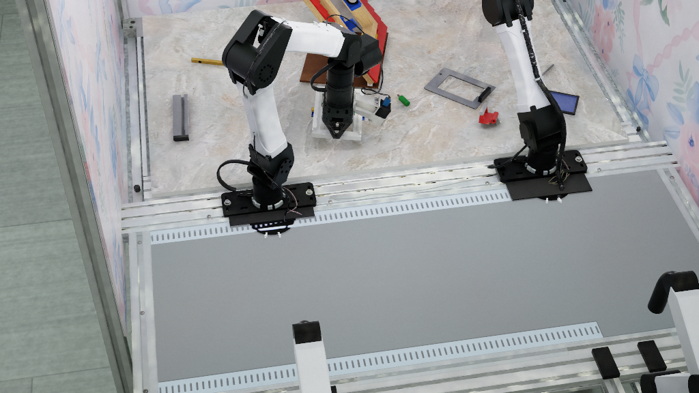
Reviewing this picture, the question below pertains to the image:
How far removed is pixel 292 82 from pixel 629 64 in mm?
821

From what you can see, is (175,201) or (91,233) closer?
(91,233)

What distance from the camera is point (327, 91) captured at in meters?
2.182

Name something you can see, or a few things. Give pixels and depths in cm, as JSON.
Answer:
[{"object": "long dark grey bar", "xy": [181, 128], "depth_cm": 236.9}]

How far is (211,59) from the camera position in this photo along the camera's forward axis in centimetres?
255.2

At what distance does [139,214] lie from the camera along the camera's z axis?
217.5 centimetres

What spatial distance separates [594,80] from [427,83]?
1.344ft

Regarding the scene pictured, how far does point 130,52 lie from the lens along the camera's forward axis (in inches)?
104.74

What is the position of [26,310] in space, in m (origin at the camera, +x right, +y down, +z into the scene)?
(-0.931, 0.330, 2.961)

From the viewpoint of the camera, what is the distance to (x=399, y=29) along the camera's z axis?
2666mm

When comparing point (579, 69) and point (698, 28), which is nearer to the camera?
point (698, 28)

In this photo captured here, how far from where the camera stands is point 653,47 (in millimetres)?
2354

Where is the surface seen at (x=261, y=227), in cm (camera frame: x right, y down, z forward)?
(-18.4, 6.5, 215.2)

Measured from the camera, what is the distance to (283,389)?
6.115 ft

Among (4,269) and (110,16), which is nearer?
(110,16)

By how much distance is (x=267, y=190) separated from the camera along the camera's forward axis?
213.8 centimetres

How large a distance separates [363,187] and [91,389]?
1.047m

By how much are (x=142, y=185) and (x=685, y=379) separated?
1249mm
